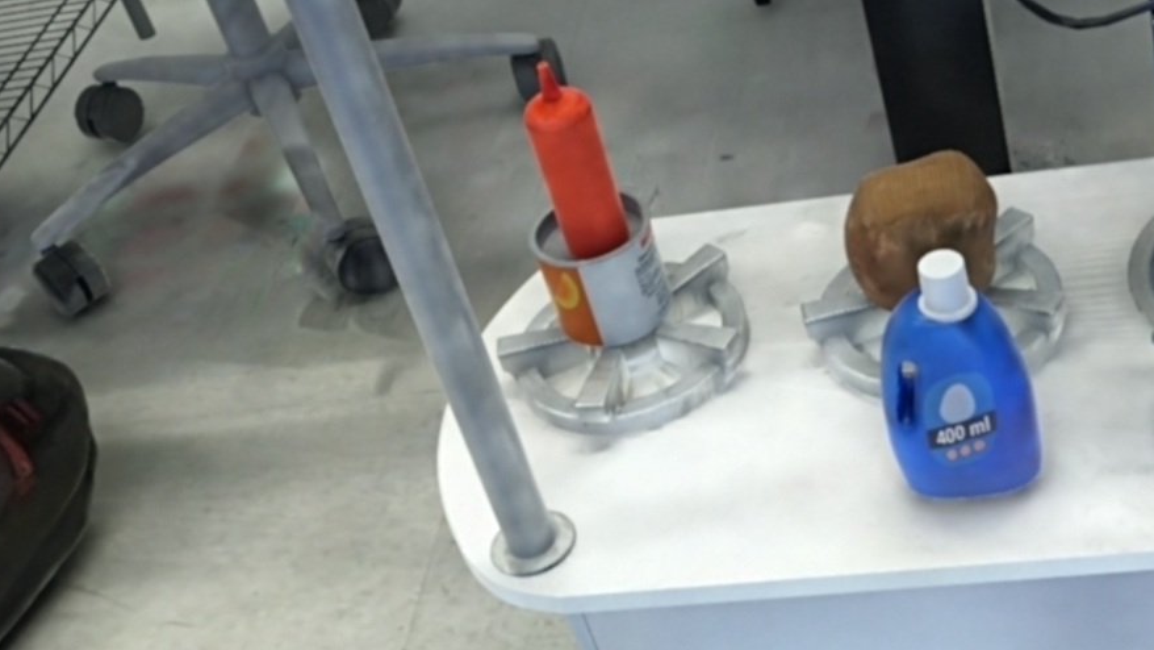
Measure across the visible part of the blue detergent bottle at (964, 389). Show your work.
True size ≈ 6.9 cm
Edge pixels: (882, 403), (1031, 378)
Apparent size = √((1031 − 882)² + (403 − 378)²) = 151 px
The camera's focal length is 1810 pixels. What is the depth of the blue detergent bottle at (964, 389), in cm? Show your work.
Depth = focal length × true size ÷ apparent size = 1810 × 6.9 ÷ 151 = 82.7 cm
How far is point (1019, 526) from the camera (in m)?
0.84
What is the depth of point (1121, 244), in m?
0.98
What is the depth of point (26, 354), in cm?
158.7
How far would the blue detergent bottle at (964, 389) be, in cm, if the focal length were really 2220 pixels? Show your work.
Depth = focal length × true size ÷ apparent size = 2220 × 6.9 ÷ 151 = 101.4 cm
